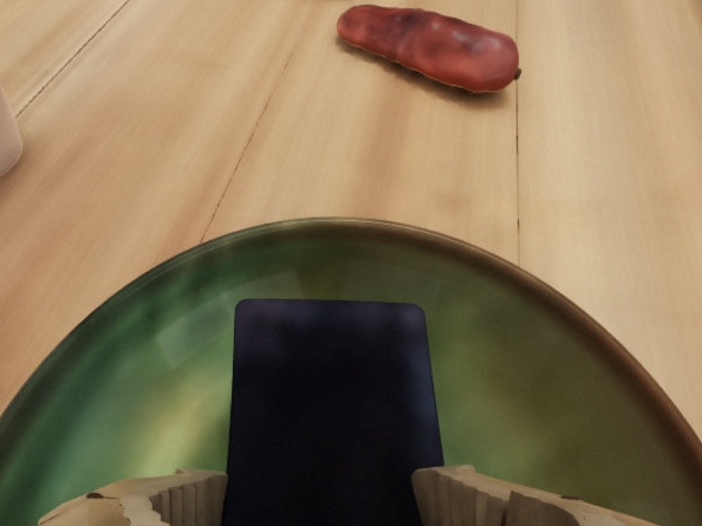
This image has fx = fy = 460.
Is the gap between the fingertips and the red pepper seen at <366, 28> smaller than 20 centimeters? (yes/no)
no
